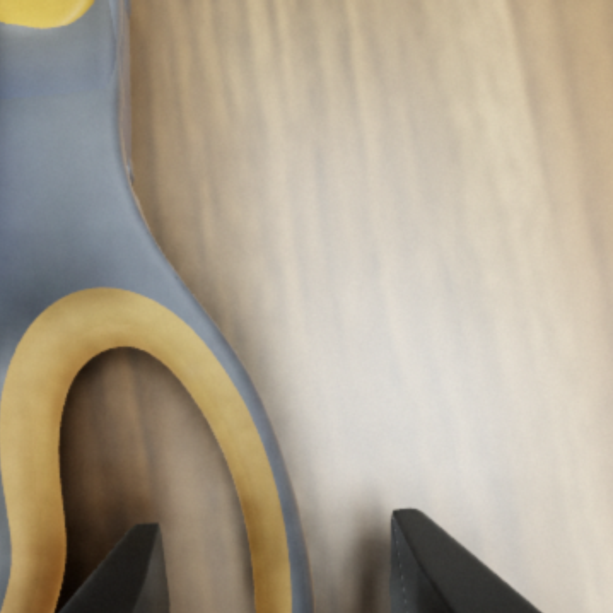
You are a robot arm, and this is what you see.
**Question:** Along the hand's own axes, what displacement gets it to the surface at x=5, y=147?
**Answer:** 3.1 cm left, 3.8 cm up, 2.8 cm forward.

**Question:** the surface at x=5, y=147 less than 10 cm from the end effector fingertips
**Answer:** Yes.

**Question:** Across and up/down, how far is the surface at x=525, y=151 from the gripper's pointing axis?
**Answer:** 3.3 cm right, 3.5 cm up.

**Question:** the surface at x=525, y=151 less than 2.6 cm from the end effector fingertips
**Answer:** No.

